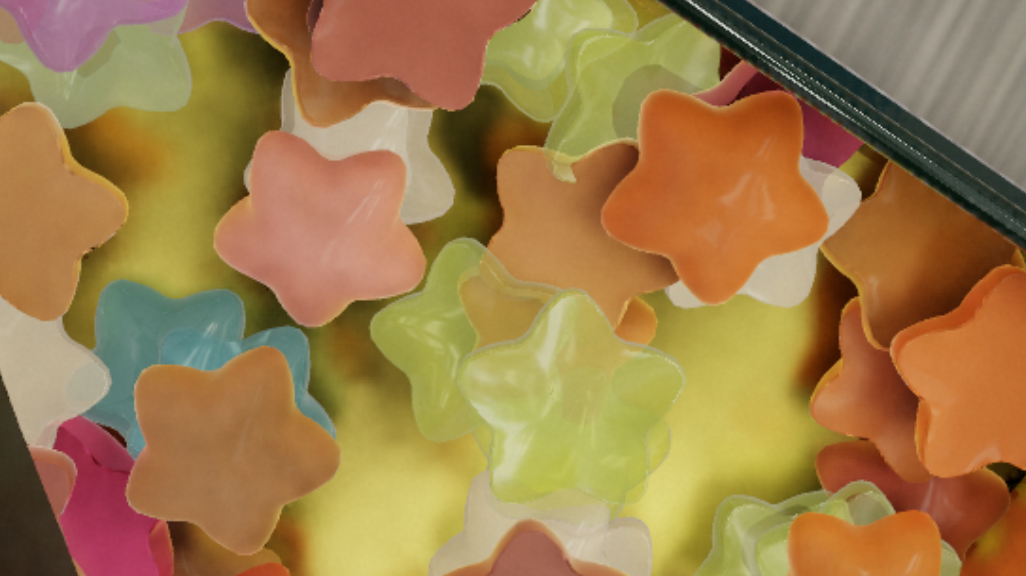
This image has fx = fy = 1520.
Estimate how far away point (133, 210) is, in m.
0.150
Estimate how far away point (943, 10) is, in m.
0.148
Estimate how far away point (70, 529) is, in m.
0.152
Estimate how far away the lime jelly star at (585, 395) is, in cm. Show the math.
Actual span ≈ 1.9 cm
Endpoints: (462, 394), (678, 397)
Span in pixels = sqrt((678 - 462)^2 + (397 - 394)^2) = 216 px
Distance = focal length * actual span / span in pixels = 1520 * 1.9 / 216 = 13.4 cm
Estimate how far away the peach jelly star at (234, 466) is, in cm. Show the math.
Actual span ≈ 1.9 cm
Endpoints: (227, 549), (244, 353)
Span in pixels = sqrt((244 - 227)^2 + (549 - 353)^2) = 197 px
Distance = focal length * actual span / span in pixels = 1520 * 1.9 / 197 = 14.7 cm
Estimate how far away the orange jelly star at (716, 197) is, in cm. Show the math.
Actual span ≈ 1.8 cm
Endpoints: (610, 196), (819, 199)
Span in pixels = sqrt((819 - 610)^2 + (199 - 196)^2) = 209 px
Distance = focal length * actual span / span in pixels = 1520 * 1.8 / 209 = 13.1 cm
